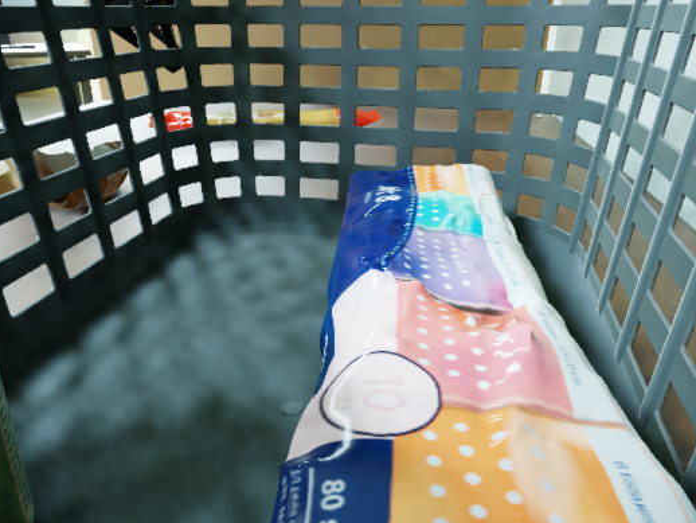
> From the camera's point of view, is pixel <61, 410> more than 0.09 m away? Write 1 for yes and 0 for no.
1
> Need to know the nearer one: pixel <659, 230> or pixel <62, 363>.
Pixel <659, 230>
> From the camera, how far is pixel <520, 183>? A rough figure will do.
0.33 m
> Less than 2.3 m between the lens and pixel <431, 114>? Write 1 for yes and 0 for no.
1
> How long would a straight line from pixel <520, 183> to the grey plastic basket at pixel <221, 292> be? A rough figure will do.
0.18 m
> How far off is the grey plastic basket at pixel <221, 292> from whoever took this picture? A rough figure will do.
0.29 m
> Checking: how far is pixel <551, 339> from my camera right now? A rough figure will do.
0.14 m
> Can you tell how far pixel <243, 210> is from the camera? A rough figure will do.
0.37 m
